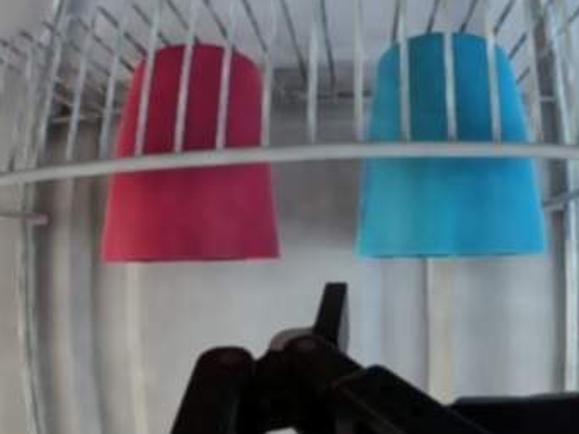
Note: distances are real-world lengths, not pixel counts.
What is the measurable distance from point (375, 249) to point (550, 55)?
6.04 inches

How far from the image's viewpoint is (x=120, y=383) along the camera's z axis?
0.865 ft

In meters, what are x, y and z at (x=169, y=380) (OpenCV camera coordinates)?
(-0.070, 0.090, 0.253)

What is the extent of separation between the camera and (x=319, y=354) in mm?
108

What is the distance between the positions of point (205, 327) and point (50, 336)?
0.105 meters

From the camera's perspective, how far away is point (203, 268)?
25.8 centimetres

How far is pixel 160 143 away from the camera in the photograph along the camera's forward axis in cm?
16.8

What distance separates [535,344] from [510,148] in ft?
0.500

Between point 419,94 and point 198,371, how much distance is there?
0.382 ft

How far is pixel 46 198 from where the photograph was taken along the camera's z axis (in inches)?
10.92

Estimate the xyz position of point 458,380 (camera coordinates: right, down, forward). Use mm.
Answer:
(87, 85, 226)

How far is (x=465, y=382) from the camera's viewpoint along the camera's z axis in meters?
0.226

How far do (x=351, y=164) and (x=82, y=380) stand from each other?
20.5 centimetres

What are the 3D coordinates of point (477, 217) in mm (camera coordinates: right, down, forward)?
(60, -1, 144)

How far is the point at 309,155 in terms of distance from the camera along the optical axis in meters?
0.128

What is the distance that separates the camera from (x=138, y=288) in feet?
0.863

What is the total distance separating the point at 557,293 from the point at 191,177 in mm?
195

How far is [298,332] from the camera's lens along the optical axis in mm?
129
